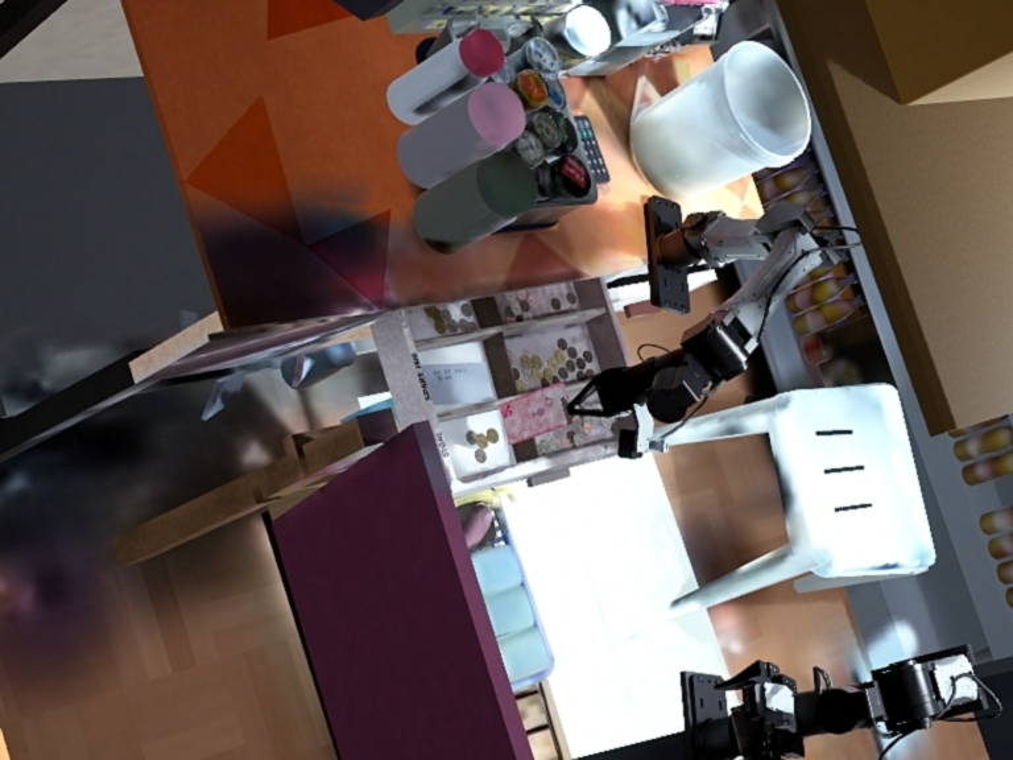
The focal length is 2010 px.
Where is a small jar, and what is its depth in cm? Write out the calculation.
Pixel: (526, 91)
Endpoints: (519, 72), (541, 108)
Span in pixels = √((541 − 519)² + (108 − 72)²) = 42 px
True span ≈ 6.3 cm
Distance = focal length × true span ÷ span in pixels = 2010 × 6.3 ÷ 42 = 301.5 cm
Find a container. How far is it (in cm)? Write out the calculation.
Pixel: (443, 215)
Endpoints: (442, 180), (476, 241)
Span in pixels = √((476 − 442)² + (241 − 180)²) = 70 px
True span ≈ 10.1 cm
Distance = focal length × true span ÷ span in pixels = 2010 × 10.1 ÷ 70 = 290.0 cm
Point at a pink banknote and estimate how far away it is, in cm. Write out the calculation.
Pixel: (519, 413)
Endpoints: (530, 393), (544, 433)
Span in pixels = √((544 − 530)² + (433 − 393)²) = 42 px
True span ≈ 6.5 cm
Distance = focal length × true span ÷ span in pixels = 2010 × 6.5 ÷ 42 = 311.1 cm
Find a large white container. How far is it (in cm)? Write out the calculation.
Pixel: (703, 129)
Endpoints: (650, 184), (797, 79)
Span in pixels = √((797 − 650)² + (184 − 79)²) = 181 px
True span ≈ 29.7 cm
Distance = focal length × true span ÷ span in pixels = 2010 × 29.7 ÷ 181 = 329.8 cm
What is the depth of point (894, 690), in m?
2.528
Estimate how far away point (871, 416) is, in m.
4.211
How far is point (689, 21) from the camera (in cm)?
322.4
